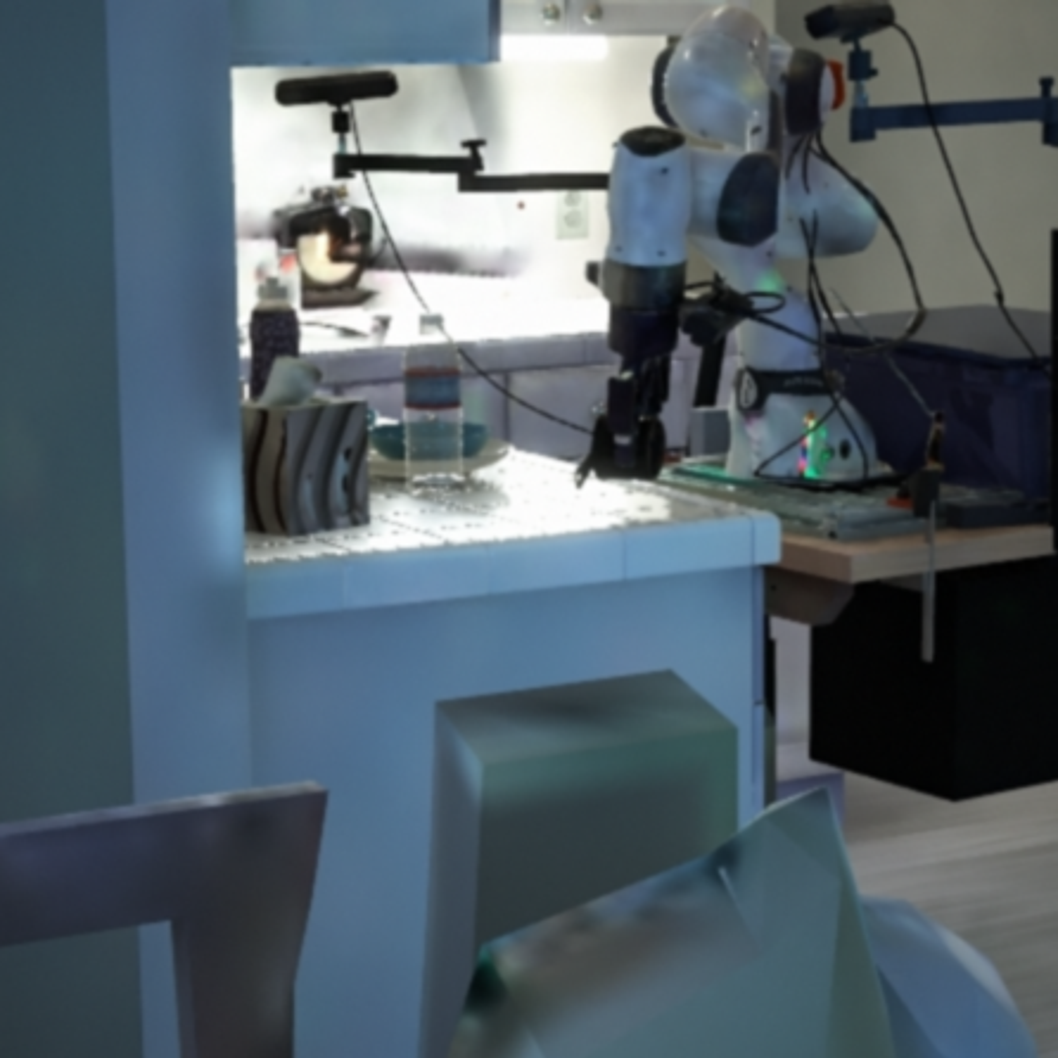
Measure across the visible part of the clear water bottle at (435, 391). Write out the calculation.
True size ≈ 18.5 cm
Endpoints: (435, 325), (435, 495)
Apparent size = 495 - 325 = 170 px
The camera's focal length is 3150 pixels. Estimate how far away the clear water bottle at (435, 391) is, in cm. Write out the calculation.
Depth = focal length * true size / apparent size = 3150 * 18.5 / 170 = 342.8 cm
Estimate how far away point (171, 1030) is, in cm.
299.7
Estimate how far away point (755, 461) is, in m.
4.037
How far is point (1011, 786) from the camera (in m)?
4.204
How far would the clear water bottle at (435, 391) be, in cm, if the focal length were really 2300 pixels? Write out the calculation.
Depth = focal length * true size / apparent size = 2300 * 18.5 / 170 = 250.3 cm
